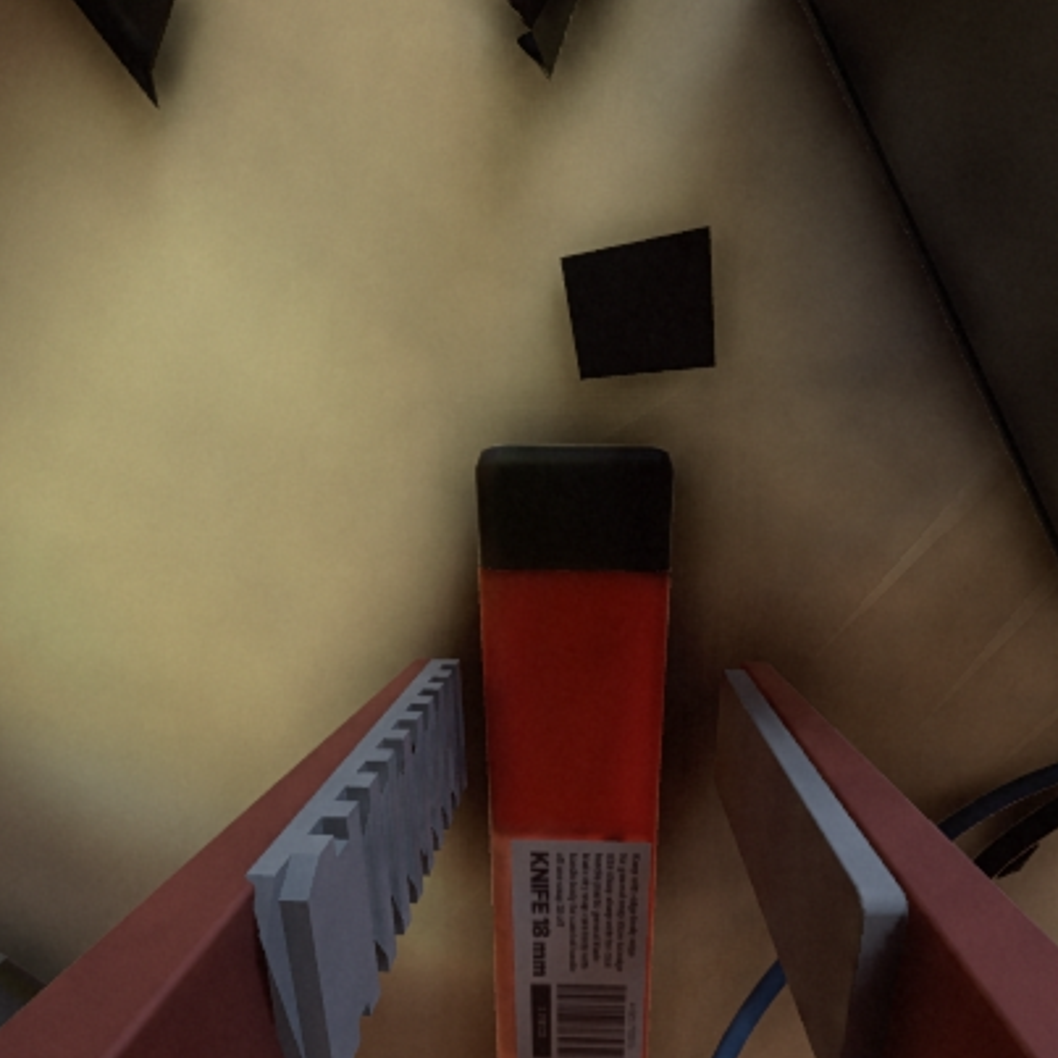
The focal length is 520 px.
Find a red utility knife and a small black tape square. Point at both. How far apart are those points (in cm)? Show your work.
Red utility knife: at (589, 552), depth ≈ 6.5 cm
Small black tape square: at (657, 332), depth ≈ 7.1 cm
Offset in the image plane ≈ 3.2 cm
Depth offset = 7.1 − 6.5 = 0.6 cm
Distance = √(offset in the image plane² + depth offset²) = √(3.2² + 0.6²) = 3.3 cm
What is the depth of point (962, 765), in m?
0.09
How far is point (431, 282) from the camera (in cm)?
7.2
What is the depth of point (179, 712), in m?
0.09
